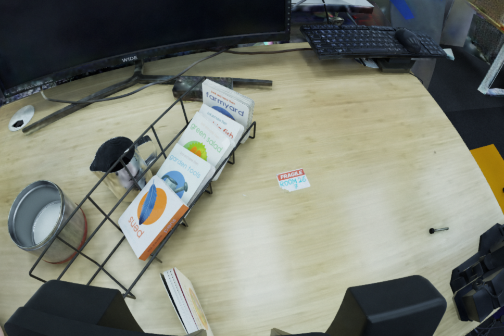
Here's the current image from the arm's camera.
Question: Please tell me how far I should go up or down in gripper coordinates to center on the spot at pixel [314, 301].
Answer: 13.7 cm down.

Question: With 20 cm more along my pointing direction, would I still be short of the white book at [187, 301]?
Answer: No.

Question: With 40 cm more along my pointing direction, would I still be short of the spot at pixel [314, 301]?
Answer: No.

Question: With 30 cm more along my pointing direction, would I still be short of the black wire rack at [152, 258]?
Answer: No.

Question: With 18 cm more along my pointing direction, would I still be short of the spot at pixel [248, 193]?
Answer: Yes.

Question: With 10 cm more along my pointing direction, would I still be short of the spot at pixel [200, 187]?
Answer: Yes.

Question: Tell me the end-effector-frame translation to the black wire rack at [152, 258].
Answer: 10.8 cm left, 6.7 cm down, 17.6 cm forward.

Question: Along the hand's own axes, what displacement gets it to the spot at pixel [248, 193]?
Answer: 1.7 cm right, 2.4 cm down, 29.9 cm forward.

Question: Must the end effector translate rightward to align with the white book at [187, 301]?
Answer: No.

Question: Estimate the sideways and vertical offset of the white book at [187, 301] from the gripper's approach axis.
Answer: 5.2 cm left, 6.9 cm down.

